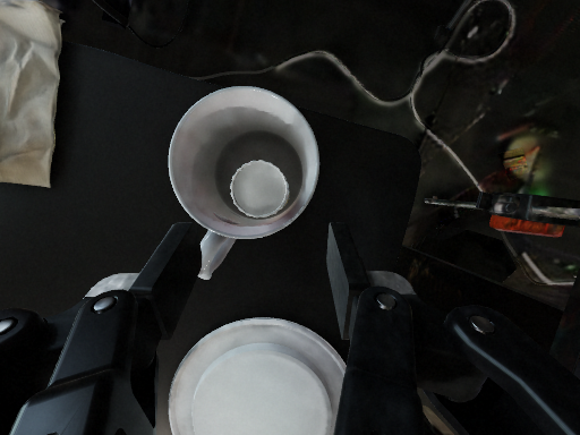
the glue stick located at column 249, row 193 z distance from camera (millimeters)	136
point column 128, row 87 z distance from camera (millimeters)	253
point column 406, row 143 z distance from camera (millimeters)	255
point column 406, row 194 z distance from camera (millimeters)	258
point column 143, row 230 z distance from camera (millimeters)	262
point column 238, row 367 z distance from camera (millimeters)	256
